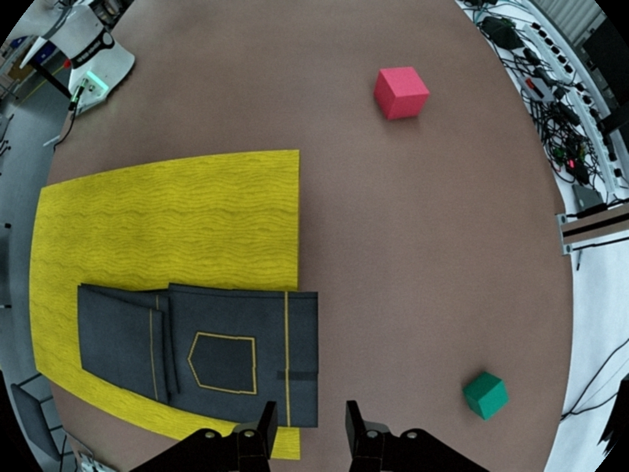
Q1. Depth estimate for the green cube seen at (478, 399), please. Give it in centimeters. Number only.
A1. 25.0

Q2. How far off is the green cube seen at (478, 399) from the denim trousers seen at (256, 359)? Give it in centimeters. Number only.
A2. 30.9

Q3. Estimate the distance between the camera and the denim trousers seen at (256, 359). Give it in centimeters. Number only.
A3. 22.5

Q4. Is the spot at pixel (246, 395) nearer the camera than the pink cube seen at (402, 95) is?
A4. yes

Q5. Range to the spot at pixel (239, 428)? Give it in centimeters. Number only.
A5. 10.1

Q6. How much distance separates the camera from the spot at pixel (564, 297)? Give it in centimeters. Number only.
A6. 31.1

Q7. Work out how far the spot at pixel (494, 455) is from the pink cube seen at (402, 95). Give it in centimeters. Number only.
A7. 66.8

